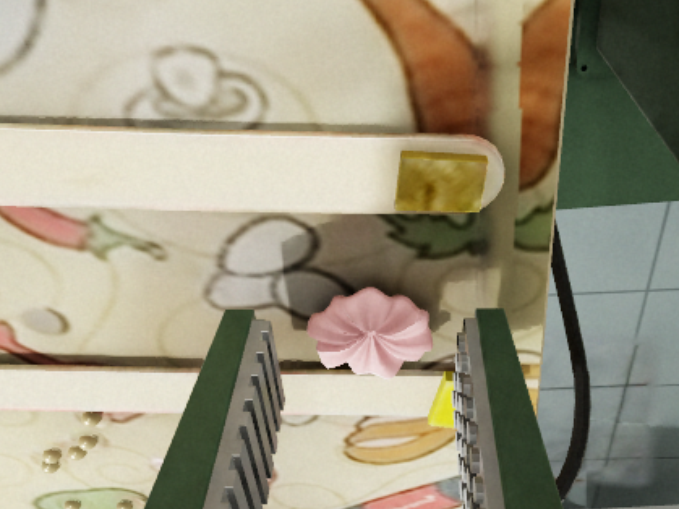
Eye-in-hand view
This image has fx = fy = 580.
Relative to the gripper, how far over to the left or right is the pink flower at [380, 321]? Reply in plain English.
0.2 cm to the right, more or less.
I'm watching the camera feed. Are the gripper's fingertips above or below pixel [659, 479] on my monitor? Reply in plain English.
The gripper's fingertips appear above pixel [659, 479] in the frame.
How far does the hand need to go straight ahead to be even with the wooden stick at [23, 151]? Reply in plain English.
Approximately 1.2 cm.
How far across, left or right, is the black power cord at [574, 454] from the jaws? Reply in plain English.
5.3 cm to the right or so.
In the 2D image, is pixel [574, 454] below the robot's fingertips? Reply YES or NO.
YES.
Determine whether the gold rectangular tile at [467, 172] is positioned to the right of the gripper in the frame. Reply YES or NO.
YES
